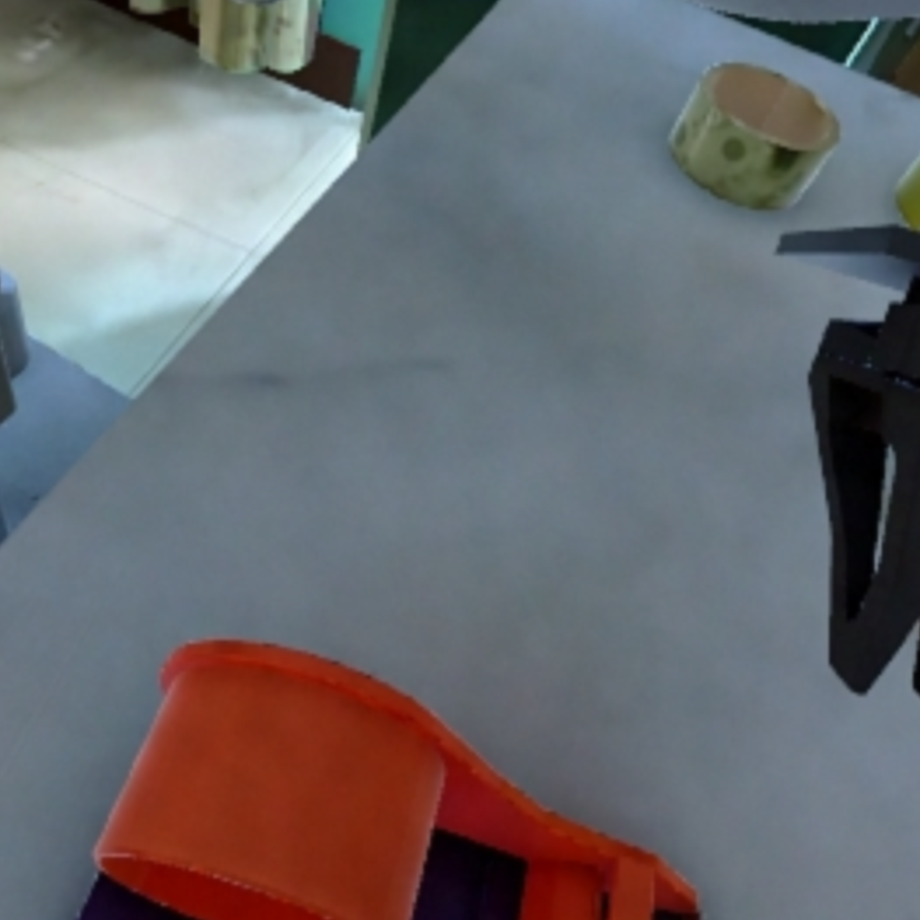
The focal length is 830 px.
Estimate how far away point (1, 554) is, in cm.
27.2
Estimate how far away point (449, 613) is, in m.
0.294
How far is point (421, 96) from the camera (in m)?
0.503
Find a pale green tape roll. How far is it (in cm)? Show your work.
Location: (781, 124)
Edge pixels: (689, 103), (817, 173)
Span in pixels = √((817 - 689)² + (173 - 103)²) = 146 px
True span ≈ 8.6 cm
Distance from the camera = focal length · true span / span in pixels = 830 · 8.6 / 146 = 48.9 cm
